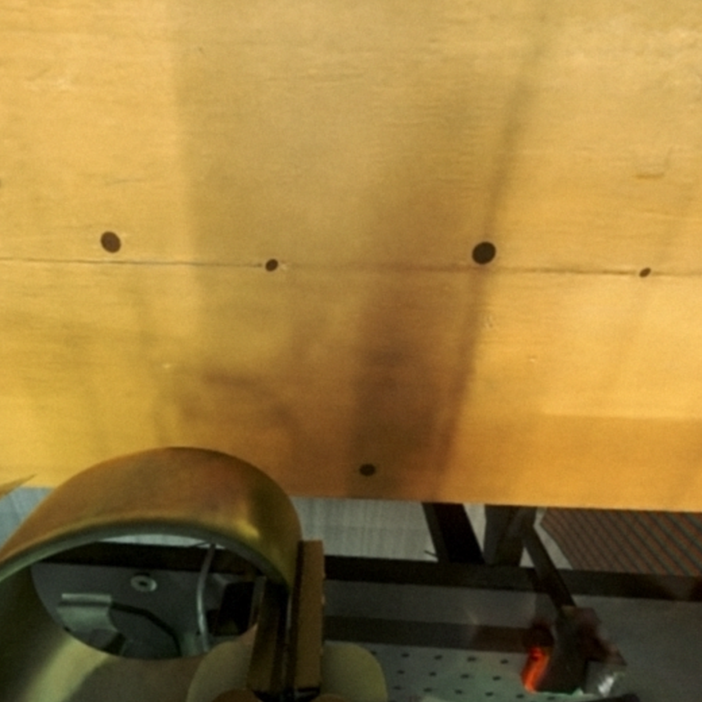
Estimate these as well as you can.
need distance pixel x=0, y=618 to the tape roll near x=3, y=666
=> 1.2 cm
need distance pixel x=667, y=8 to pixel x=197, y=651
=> 46.0 cm
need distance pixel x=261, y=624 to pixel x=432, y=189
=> 14.1 cm
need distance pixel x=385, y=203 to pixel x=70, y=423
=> 19.9 cm
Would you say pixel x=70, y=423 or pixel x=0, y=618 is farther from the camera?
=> pixel x=70, y=423
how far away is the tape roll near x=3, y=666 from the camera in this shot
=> 9.3 cm
